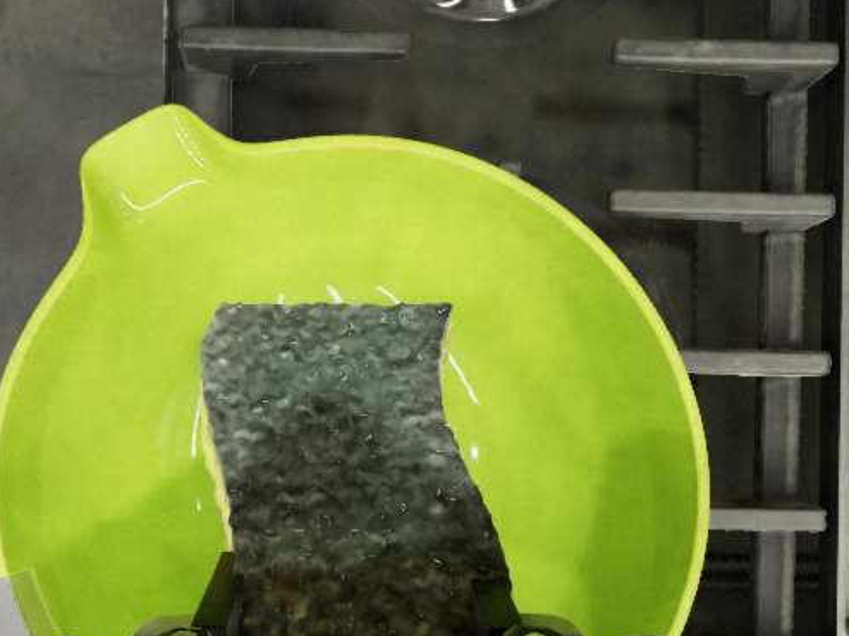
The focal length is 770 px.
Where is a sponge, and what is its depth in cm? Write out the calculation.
Pixel: (342, 528)
Opposite edges: (219, 517), (472, 481)
Apparent span = √((472 − 219)² + (517 − 481)²) = 256 px
Actual span ≈ 6.3 cm
Distance from the camera = focal length × actual span ÷ apparent span = 770 × 6.3 ÷ 256 = 18.9 cm
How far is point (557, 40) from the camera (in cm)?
36.0
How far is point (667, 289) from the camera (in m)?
0.36
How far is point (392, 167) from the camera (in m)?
0.21
